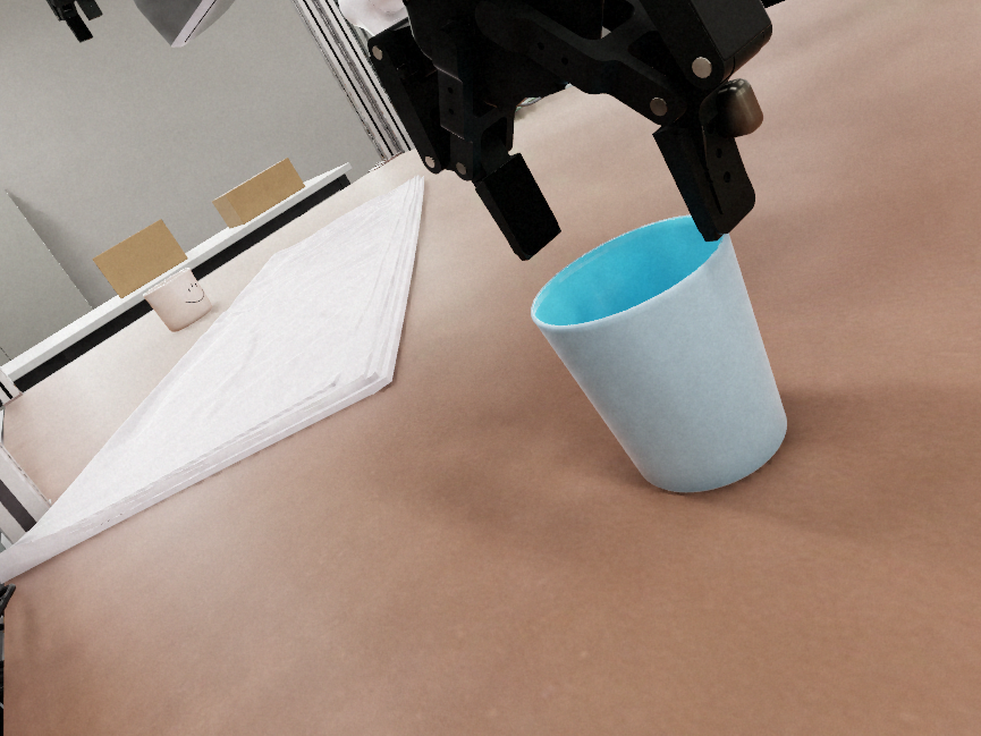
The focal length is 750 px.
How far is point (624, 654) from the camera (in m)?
0.224
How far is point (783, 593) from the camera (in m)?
0.215
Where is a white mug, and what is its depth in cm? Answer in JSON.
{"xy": [179, 289], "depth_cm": 129.0}
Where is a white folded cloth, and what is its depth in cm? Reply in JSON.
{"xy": [349, 328], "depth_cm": 67.6}
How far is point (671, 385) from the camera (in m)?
0.247
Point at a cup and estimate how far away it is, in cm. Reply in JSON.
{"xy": [677, 411], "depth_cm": 25.2}
